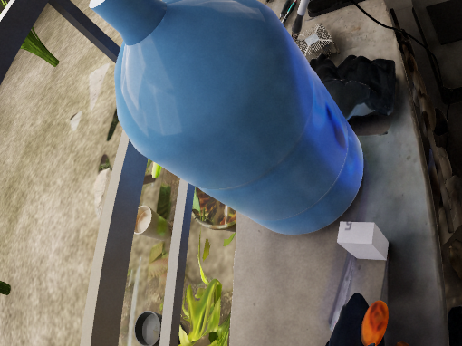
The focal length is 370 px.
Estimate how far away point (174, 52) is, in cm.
36.1
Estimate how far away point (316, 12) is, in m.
0.92
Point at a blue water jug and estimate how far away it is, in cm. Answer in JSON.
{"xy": [230, 113], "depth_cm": 37.0}
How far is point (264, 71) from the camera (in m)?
0.38
